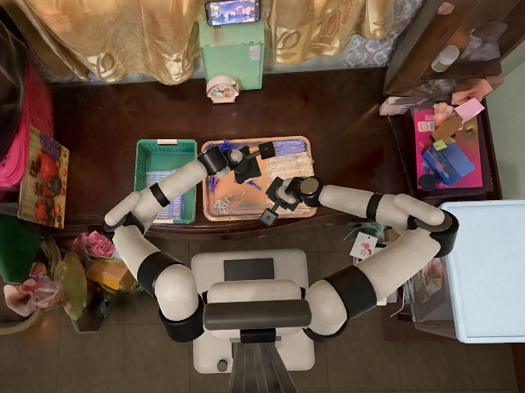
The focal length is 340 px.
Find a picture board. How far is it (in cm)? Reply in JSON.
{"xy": [52, 178], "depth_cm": 118.9}
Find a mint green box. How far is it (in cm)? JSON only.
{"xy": [247, 38], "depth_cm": 105.8}
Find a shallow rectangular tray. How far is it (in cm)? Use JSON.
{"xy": [244, 212], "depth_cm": 121.3}
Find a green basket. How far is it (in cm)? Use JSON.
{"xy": [152, 162], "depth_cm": 126.3}
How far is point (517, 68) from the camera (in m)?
1.390
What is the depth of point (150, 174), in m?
1.256
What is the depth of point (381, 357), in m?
1.482
